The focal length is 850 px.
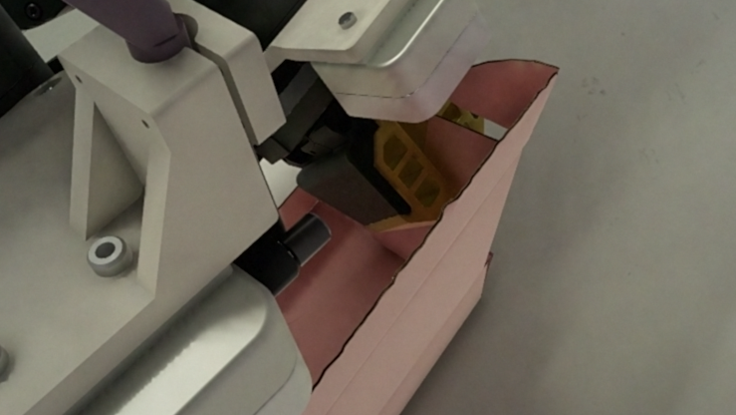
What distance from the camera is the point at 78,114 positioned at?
11.4 centimetres

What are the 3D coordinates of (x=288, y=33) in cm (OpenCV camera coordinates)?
(-2.5, -5.4, 27.4)

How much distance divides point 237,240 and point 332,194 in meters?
0.227

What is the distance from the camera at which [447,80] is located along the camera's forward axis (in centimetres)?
25.7

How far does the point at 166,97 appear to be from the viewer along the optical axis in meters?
0.099

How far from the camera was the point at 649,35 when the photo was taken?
1.659ft

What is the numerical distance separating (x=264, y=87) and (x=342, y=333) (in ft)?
1.020

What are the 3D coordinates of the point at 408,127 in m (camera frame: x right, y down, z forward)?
(0.016, -0.032, 0.342)

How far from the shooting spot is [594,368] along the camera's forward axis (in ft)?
1.323

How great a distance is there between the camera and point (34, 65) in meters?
0.172

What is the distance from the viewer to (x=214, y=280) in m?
0.119

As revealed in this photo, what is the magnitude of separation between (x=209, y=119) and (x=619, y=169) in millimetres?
388

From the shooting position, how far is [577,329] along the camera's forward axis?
16.27 inches

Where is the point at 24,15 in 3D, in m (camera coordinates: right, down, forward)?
(-0.092, -0.051, 0.240)

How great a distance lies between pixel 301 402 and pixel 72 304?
0.036 m

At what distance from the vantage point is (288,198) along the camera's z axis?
40.5 cm

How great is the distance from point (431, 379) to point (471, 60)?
0.187 m
